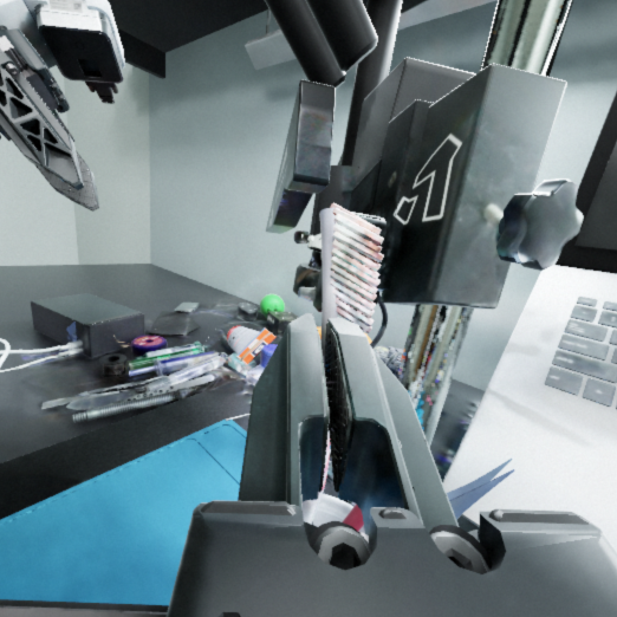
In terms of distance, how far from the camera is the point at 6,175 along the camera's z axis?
1.31 meters

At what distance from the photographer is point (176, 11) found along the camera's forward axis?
687 mm

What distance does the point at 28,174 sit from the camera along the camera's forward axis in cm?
136.5

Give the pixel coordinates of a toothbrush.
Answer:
[346, 238]

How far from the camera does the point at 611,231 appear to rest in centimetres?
31.3

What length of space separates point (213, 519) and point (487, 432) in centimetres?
28.5

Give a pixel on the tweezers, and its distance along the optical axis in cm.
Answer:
(456,499), 10.8 cm

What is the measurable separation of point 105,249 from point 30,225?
44.6 cm

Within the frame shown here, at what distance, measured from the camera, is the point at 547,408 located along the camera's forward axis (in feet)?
0.83

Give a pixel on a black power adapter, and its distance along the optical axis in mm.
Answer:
[97,329], 396 mm

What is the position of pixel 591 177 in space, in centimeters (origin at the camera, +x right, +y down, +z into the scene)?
(27.2, -12.4, 32.4)

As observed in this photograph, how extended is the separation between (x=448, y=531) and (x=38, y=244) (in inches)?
78.88

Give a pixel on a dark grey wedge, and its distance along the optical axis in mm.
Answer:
(163,323), 550 mm

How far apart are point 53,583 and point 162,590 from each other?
0.186 ft

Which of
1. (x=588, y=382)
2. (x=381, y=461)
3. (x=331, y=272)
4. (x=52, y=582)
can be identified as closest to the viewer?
(x=381, y=461)

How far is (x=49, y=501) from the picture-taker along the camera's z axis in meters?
0.18

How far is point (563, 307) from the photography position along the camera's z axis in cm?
30.5

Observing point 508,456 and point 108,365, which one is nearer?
point 508,456

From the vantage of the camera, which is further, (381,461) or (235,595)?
(381,461)

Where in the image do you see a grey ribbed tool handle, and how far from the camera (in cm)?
[173,395], 33.3 cm

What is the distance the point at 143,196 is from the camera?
1074 millimetres

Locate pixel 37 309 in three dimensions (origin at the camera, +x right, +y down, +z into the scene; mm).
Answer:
(-413, 6, 433)

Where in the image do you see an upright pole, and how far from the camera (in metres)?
(519, 7), 0.162 metres
